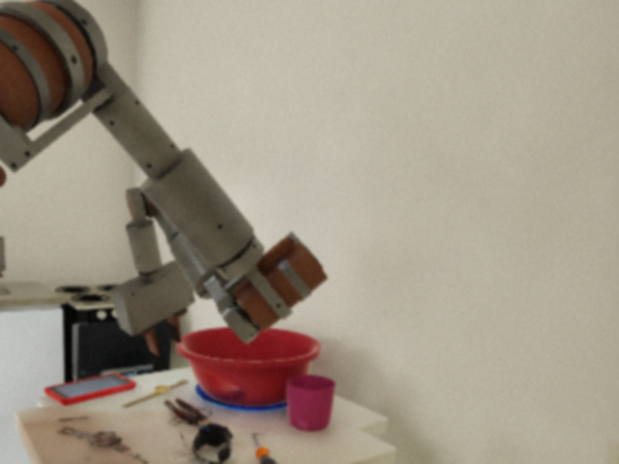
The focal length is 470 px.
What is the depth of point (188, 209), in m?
0.524
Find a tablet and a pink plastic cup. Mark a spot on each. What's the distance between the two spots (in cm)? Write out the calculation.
Tablet: pixel (56, 392), depth ≈ 108.5 cm
Pink plastic cup: pixel (312, 404), depth ≈ 94.6 cm
Gap across the image ≈ 57.8 cm
Depth gap = 108.5 - 94.6 = 13.9 cm
Distance = sqrt(gap across the image^2 + depth gap^2) = sqrt(57.8^2 + 13.9^2) = 59.4 cm
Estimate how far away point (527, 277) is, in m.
0.839
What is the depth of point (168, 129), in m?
2.033
